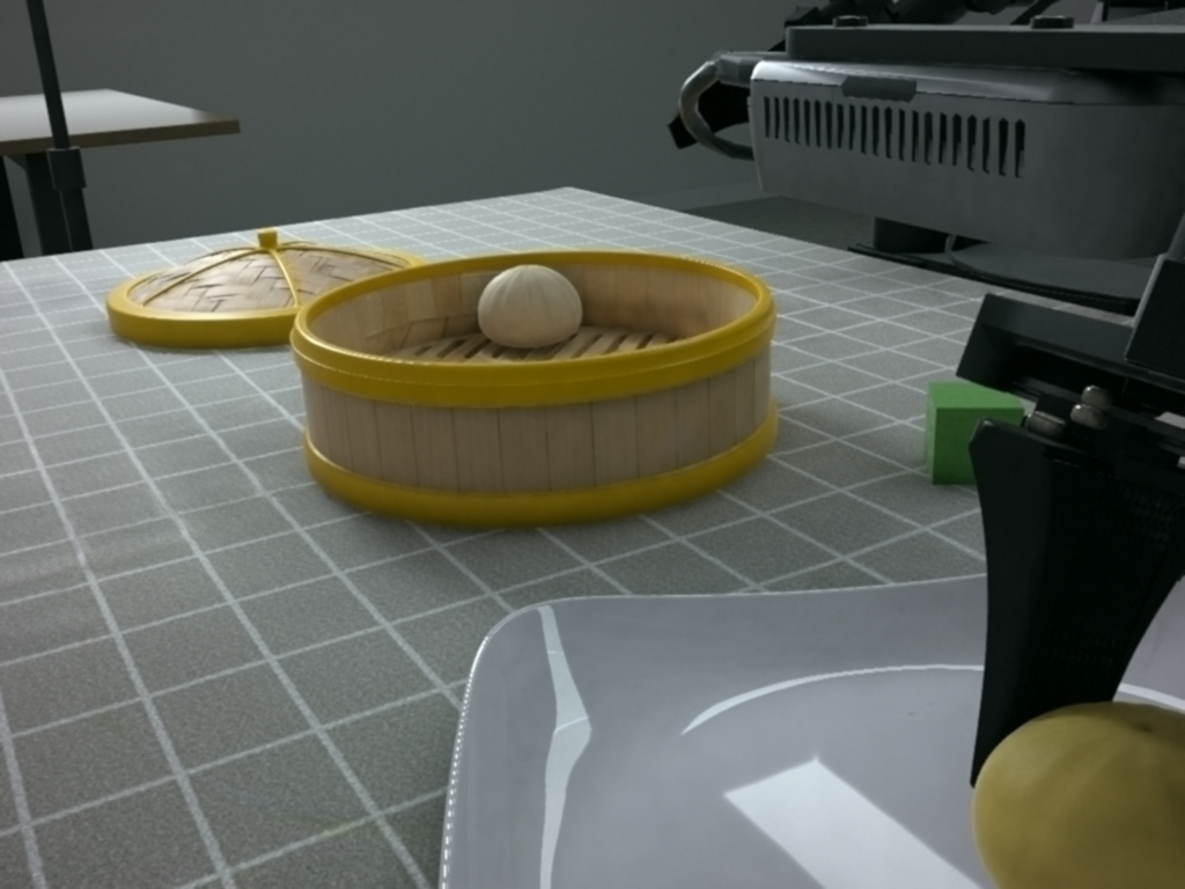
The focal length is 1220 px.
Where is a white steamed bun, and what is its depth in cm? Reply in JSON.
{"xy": [532, 310], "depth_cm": 60.7}
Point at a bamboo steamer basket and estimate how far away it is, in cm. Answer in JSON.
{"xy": [390, 445], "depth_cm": 48.3}
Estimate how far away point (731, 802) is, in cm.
30.0
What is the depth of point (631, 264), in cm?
64.2
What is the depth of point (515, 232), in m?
1.07
